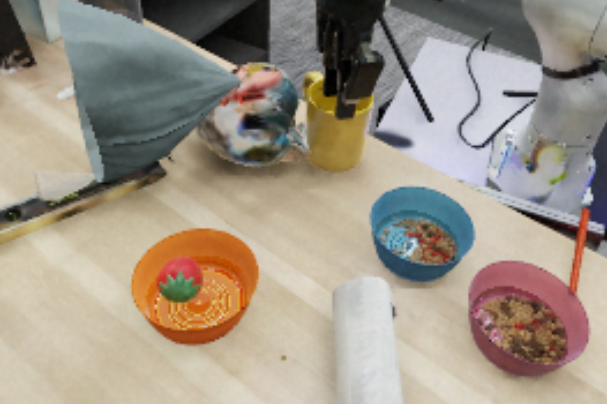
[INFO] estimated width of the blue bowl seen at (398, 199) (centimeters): 12.2
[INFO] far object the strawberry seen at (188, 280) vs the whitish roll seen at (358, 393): strawberry
